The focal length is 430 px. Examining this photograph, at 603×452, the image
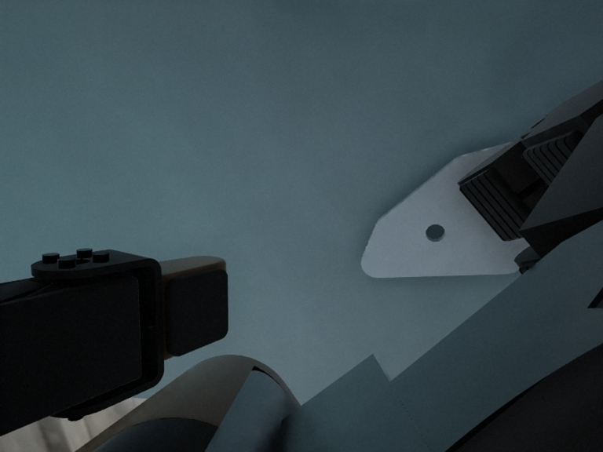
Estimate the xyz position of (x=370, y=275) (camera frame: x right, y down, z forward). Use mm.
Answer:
(27, 20, 169)

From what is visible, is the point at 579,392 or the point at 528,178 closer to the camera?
the point at 579,392

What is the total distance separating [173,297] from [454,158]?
0.103m

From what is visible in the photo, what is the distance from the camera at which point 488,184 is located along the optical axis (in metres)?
0.115

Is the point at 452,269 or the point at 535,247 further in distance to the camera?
the point at 452,269

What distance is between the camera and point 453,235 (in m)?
0.157

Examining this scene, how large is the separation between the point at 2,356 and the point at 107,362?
23mm

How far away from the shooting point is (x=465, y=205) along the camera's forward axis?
0.153 meters

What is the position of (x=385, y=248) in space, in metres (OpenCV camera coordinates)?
(0.032, 0.009, 0.164)

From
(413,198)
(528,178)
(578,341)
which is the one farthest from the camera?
(413,198)

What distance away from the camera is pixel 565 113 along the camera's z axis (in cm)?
8.2

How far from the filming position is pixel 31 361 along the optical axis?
0.299ft

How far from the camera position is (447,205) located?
0.154m

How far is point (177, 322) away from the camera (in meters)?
0.118

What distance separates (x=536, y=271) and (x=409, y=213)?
0.449 feet

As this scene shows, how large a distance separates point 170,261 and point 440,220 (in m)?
0.094

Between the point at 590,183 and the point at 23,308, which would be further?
the point at 23,308

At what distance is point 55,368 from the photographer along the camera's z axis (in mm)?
95

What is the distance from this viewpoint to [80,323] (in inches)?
3.89

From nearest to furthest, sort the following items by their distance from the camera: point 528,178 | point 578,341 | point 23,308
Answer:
point 578,341 → point 23,308 → point 528,178

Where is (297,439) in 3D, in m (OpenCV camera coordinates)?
(0.000, 0.013, 0.026)
